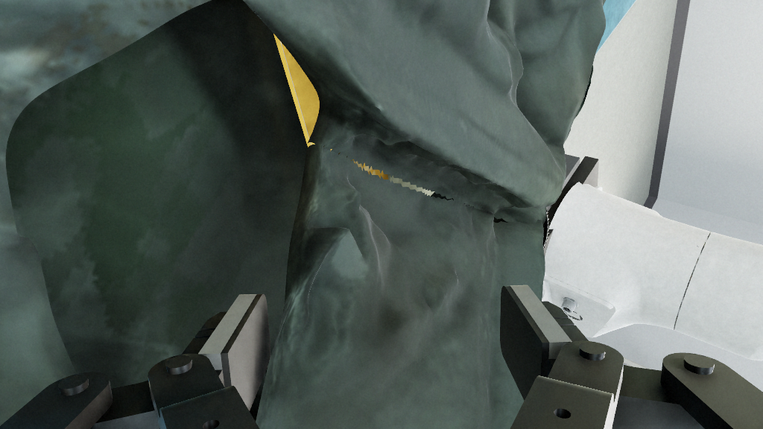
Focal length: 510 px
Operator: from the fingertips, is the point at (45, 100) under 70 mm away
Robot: no
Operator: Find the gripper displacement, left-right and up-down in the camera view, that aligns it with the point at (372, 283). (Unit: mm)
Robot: 4 mm to the left; 7 mm up
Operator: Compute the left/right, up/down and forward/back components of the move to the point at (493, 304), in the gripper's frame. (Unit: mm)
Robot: 60 mm to the right; 46 mm down; 115 mm forward
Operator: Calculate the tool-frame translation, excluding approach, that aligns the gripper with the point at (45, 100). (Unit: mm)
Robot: 105 mm to the left; 63 mm up
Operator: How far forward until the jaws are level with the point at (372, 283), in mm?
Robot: 12 mm
